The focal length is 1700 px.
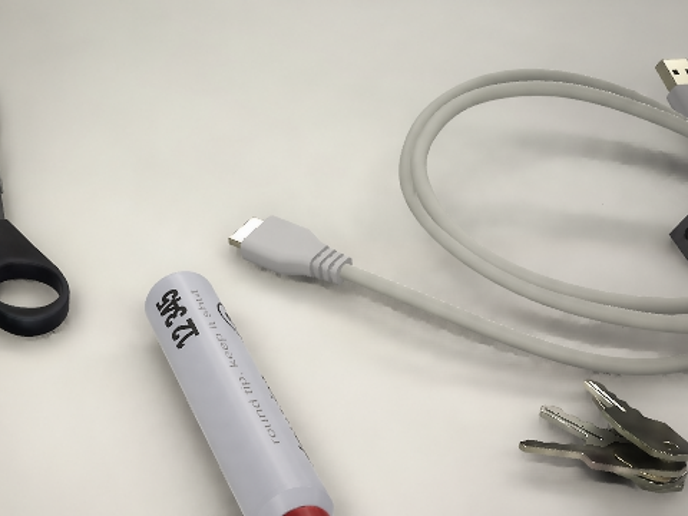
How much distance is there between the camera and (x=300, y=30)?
63.0 centimetres

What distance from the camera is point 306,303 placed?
470mm

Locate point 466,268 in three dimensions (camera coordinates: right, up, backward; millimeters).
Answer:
(36, -3, -494)

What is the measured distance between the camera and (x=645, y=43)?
0.650 meters

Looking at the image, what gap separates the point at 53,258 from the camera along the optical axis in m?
0.477

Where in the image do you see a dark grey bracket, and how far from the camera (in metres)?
[678,232], 0.516 metres

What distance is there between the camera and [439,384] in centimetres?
44.2

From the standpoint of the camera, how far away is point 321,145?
552 mm

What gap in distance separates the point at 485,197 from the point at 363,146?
47 mm

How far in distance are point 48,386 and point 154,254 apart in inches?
2.77

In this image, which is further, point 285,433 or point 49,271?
point 49,271

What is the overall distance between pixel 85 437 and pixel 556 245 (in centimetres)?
16.8

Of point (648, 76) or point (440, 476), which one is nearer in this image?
point (440, 476)

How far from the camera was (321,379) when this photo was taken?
43.9 centimetres

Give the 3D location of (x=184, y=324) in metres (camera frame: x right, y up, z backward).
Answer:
(-0.040, -0.017, -0.424)

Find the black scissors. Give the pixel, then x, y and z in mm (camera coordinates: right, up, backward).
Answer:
(2,238), at (-95, 5, -472)

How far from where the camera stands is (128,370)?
17.10 inches

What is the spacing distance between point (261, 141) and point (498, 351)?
0.131 metres

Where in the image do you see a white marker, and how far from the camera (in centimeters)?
(267,473), 37.5 centimeters
